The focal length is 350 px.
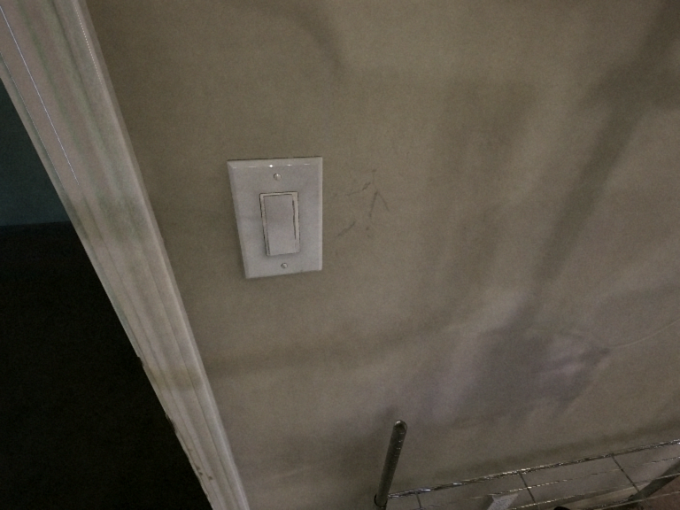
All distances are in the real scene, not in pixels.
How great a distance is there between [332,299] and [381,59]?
0.245 metres

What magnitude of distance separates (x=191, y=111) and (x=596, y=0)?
1.066 ft

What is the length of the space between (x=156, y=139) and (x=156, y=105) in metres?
0.025

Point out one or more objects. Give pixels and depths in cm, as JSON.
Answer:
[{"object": "wire rack", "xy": [383, 492], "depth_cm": 66.7}, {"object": "light switch rocker", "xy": [274, 220], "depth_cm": 31.4}]

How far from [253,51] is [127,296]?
0.247 meters

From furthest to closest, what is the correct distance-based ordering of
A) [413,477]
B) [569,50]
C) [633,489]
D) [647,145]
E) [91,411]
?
[91,411]
[633,489]
[413,477]
[647,145]
[569,50]

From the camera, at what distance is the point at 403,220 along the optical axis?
35.5 centimetres

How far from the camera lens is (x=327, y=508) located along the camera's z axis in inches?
30.32

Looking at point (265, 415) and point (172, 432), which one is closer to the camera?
point (265, 415)

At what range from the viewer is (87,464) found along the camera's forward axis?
1.330 meters

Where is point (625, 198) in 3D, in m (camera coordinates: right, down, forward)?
(0.332, -0.065, 0.402)

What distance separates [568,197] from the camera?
383 millimetres

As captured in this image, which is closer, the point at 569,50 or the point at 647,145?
the point at 569,50

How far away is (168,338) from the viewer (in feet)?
1.198

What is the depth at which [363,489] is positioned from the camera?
749mm

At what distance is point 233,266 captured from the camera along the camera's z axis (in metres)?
0.344

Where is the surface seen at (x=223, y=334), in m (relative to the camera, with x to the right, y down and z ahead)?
(-0.133, 0.091, 0.395)

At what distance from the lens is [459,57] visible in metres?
0.274
